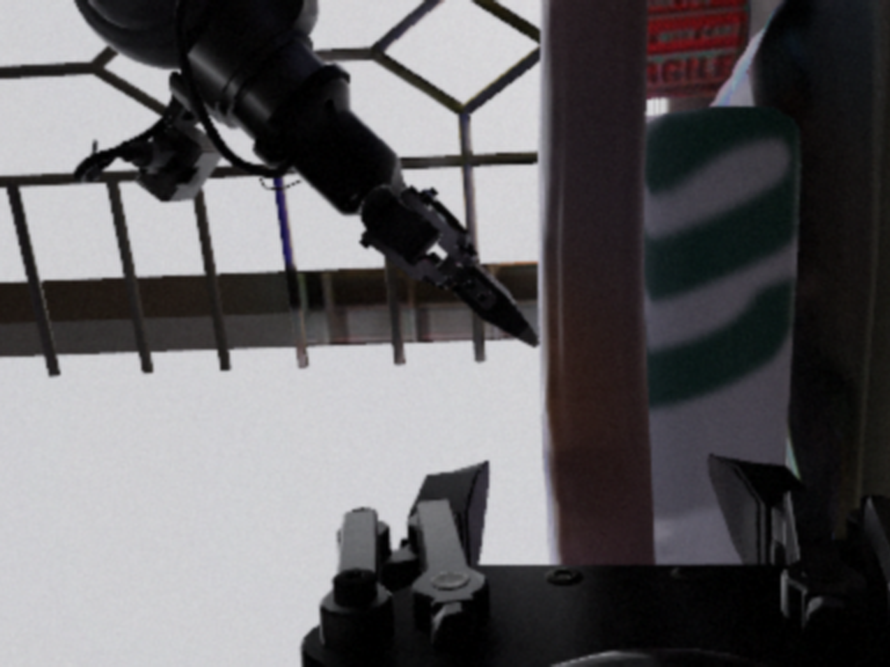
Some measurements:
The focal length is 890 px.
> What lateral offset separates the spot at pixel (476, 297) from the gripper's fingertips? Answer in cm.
6 centimeters left
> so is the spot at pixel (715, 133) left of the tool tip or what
no
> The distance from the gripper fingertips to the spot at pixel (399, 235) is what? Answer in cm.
28 centimeters
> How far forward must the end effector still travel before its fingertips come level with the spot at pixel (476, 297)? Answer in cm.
29 centimeters
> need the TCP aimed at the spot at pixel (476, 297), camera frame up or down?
up
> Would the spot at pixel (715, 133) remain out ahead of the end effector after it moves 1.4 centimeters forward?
yes
